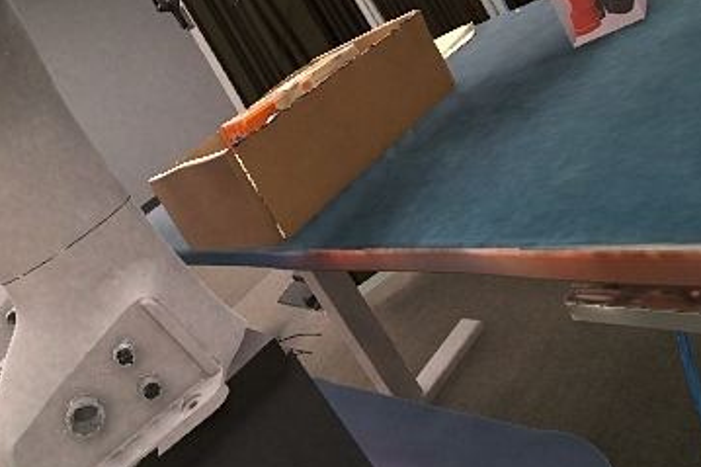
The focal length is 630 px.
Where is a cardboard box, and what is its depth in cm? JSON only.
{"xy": [356, 102], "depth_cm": 77.3}
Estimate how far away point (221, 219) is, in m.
0.770
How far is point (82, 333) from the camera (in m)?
0.419
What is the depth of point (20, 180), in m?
0.406
